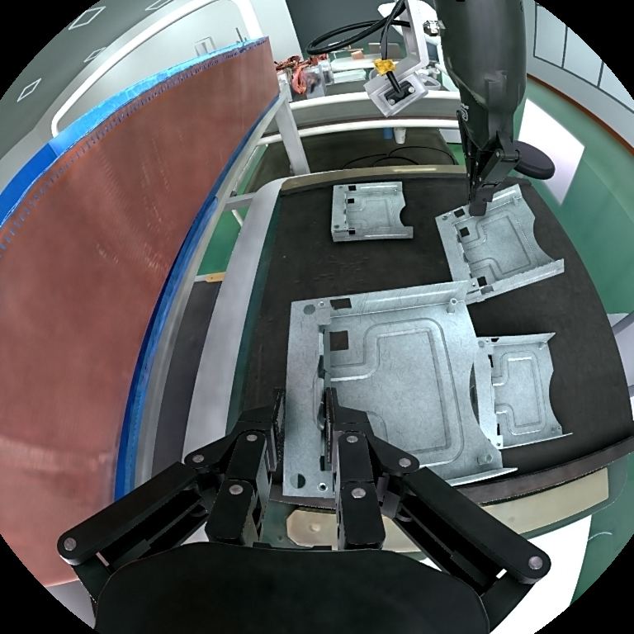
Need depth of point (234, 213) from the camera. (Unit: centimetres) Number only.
118.7
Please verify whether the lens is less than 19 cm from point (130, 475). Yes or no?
Yes.
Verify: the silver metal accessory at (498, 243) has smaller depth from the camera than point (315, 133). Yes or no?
Yes.
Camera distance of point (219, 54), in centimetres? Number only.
9.0
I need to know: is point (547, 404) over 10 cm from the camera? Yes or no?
Yes.
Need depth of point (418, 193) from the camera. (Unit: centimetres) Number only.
40.1
